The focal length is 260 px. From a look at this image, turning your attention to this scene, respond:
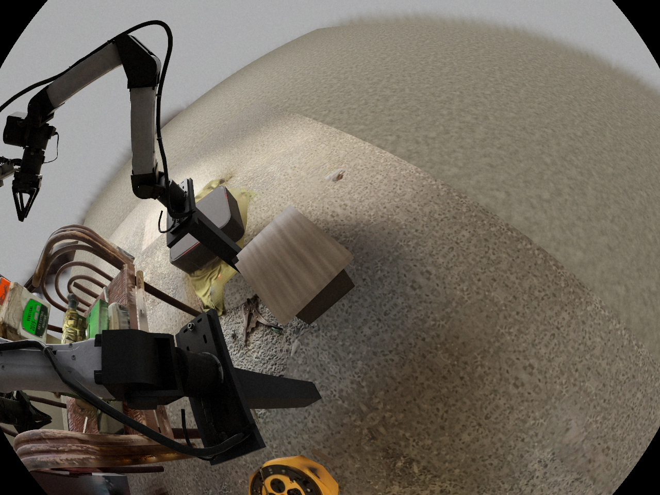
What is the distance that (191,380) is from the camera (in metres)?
0.244

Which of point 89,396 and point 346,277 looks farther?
point 346,277

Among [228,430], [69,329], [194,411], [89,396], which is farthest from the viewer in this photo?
[69,329]

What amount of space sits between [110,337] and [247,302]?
24.53 inches

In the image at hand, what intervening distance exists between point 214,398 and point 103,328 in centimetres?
31.7

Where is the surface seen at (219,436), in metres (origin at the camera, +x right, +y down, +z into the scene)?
(-0.138, 0.236, 0.241)

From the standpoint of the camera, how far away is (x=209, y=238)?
0.663m

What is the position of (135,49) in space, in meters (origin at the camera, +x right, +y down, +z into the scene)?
(-0.351, -0.359, 0.274)

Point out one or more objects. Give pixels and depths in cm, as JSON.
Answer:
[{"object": "locking pliers", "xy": [250, 308], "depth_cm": 80.1}, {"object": "low stool", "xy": [302, 252], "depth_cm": 62.0}]

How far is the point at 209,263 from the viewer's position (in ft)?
3.173

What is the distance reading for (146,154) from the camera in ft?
1.438

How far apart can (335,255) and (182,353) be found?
39.1cm

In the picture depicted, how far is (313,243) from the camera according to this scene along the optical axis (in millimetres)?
622

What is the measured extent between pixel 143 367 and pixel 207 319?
148mm

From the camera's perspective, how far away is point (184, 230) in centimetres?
51.3

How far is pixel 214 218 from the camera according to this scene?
931 millimetres

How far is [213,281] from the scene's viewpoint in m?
0.908

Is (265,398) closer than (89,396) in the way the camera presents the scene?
No
